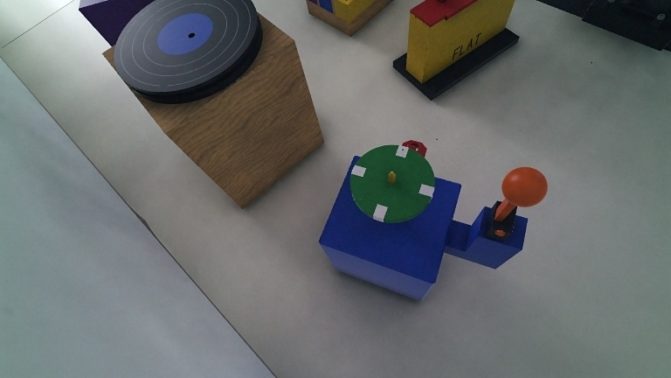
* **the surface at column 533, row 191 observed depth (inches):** 7.4
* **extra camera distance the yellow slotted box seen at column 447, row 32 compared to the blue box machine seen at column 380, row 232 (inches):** 5.6
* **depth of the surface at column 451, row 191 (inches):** 12.6
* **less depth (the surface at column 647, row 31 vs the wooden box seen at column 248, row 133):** wooden box seen at column 248, row 133
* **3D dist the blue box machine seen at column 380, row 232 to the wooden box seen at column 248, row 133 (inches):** 7.4
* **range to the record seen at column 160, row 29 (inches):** 13.6
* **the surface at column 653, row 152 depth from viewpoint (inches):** 16.9
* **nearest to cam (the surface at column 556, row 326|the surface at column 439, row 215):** surface at column 439, row 215
